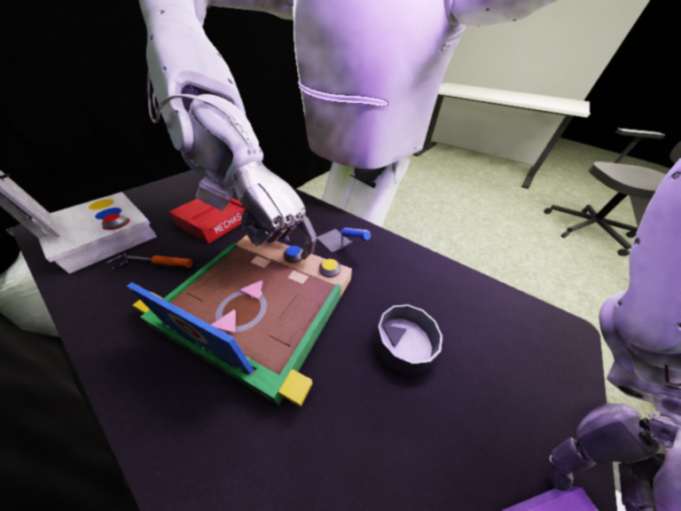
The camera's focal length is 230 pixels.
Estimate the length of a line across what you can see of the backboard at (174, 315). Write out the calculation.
Actual size ~ 17.7 cm
Opposite edges: (131, 290), (247, 359)
Apparent size = sqrt((247 - 131)**2 + (359 - 290)**2) = 135 px
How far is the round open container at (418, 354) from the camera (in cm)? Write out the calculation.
Actual size ~ 10.6 cm
Opposite edges: (397, 371), (419, 308)
Apparent size = sqrt((419 - 397)**2 + (371 - 308)**2) = 67 px
Distance = focal length * actual size / apparent size = 230 * 10.6 / 67 = 36.4 cm
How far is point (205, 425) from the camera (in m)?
0.30
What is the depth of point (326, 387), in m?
0.33
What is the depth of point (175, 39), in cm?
31.0
